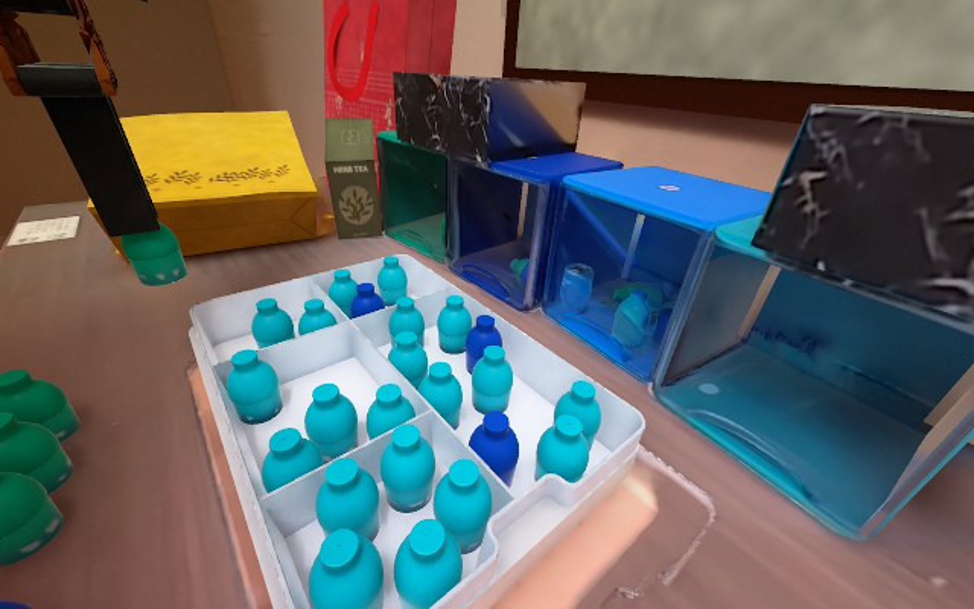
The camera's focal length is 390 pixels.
Question: Pick the farther one: the small green cylinder near [162, 265] or the black marble box near [490, 110].
Answer: The black marble box

Question: Need the black marble box near [490, 110]'s length. Use centimeters.
Answer: About 17.9 cm

Question: distance camera the small teal cylinder near [352, 564]
Use centimeters.
Answer: About 13.2 cm

